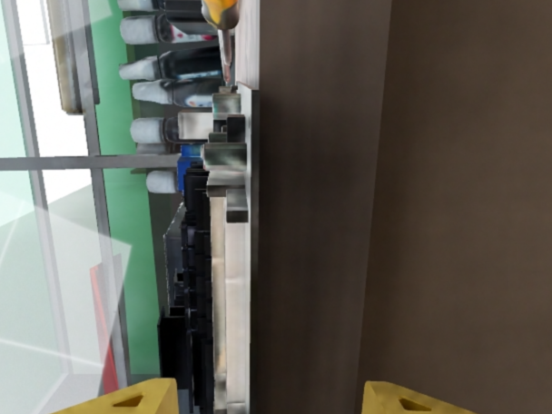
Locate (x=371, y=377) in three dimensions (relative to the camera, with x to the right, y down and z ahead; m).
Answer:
(0.038, 0.068, 0.170)

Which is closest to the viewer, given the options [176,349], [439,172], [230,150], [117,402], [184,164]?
[117,402]

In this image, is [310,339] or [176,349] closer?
[310,339]

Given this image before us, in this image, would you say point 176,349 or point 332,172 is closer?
point 332,172

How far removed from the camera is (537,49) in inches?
5.40

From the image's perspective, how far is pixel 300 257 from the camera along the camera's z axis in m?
0.116

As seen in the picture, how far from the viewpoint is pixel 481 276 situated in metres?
0.161

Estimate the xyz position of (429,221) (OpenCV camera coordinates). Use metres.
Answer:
(0.055, 0.005, 0.152)

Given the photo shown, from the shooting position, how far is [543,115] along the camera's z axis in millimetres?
144

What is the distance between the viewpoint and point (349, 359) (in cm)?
12.8

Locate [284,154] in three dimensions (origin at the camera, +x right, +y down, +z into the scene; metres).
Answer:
(0.002, -0.013, 0.107)

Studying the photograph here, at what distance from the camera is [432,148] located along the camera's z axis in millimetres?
144

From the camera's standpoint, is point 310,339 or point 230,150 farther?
point 310,339

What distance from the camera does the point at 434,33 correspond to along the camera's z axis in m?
0.132

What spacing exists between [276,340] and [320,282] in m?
0.022

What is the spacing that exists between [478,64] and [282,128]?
0.075 meters

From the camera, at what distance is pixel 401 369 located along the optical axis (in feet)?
0.559

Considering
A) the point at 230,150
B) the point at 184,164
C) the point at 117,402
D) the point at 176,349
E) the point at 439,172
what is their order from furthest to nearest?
the point at 184,164, the point at 176,349, the point at 439,172, the point at 230,150, the point at 117,402

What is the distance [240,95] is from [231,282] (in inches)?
2.47

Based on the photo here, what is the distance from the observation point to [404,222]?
15.1 centimetres

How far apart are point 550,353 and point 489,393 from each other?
0.095 feet
